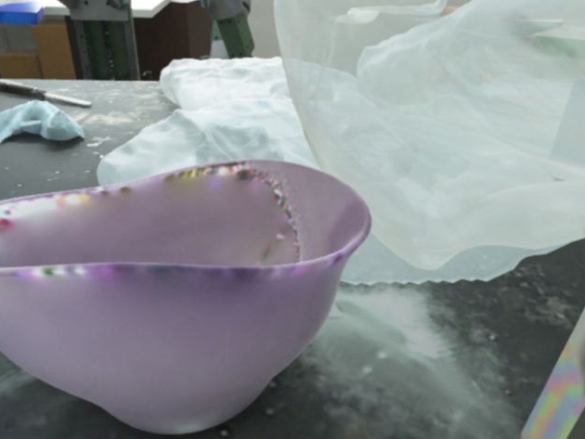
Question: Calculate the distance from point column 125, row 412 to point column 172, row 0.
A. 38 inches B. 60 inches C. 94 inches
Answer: C.

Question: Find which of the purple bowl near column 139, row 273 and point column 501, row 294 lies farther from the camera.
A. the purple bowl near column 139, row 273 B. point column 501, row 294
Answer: B.

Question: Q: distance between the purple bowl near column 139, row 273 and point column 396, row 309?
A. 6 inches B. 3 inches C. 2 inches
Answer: A.

